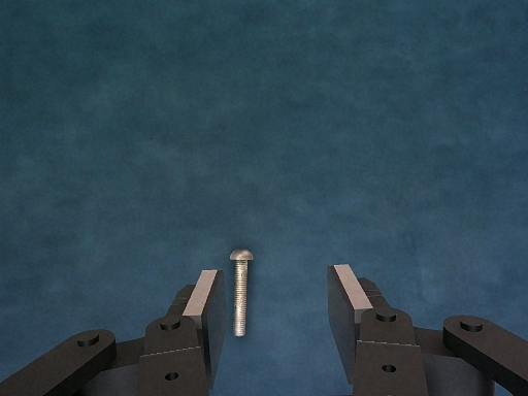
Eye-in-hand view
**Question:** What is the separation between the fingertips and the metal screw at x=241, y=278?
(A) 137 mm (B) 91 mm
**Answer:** A

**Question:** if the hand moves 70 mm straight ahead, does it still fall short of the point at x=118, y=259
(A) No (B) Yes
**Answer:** B

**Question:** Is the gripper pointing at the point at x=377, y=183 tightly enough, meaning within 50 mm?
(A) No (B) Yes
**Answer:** A

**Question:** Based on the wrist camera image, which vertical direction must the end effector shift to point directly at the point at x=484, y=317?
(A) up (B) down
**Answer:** B

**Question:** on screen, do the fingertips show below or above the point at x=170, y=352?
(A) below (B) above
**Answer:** B

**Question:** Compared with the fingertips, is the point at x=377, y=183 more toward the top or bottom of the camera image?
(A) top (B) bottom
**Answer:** A

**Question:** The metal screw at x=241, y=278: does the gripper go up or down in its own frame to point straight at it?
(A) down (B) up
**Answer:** A

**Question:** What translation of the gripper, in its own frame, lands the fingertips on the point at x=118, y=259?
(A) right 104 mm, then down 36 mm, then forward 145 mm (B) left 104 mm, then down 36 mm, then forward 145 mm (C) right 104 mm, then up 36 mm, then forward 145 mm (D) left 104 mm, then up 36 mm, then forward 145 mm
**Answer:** B

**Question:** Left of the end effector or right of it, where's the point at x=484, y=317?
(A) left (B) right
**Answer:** B

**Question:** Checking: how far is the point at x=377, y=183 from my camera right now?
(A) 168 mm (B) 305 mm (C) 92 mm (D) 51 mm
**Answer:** B

